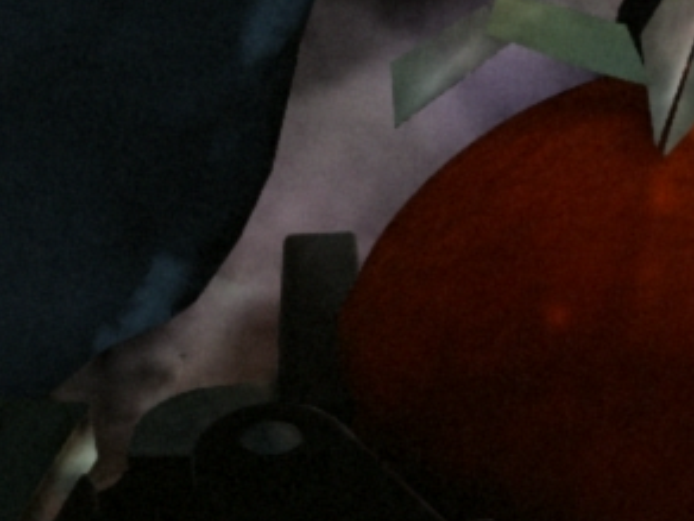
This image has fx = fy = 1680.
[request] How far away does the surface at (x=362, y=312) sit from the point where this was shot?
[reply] about 13.7 cm
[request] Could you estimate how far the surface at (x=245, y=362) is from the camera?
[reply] about 21.9 cm
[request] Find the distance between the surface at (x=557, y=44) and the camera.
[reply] about 12.2 cm
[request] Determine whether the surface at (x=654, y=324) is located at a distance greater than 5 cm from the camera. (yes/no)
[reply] yes
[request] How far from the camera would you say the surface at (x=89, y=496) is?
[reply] about 11.8 cm
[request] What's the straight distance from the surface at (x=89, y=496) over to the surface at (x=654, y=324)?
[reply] about 4.1 cm
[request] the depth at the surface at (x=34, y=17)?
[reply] about 14.3 cm
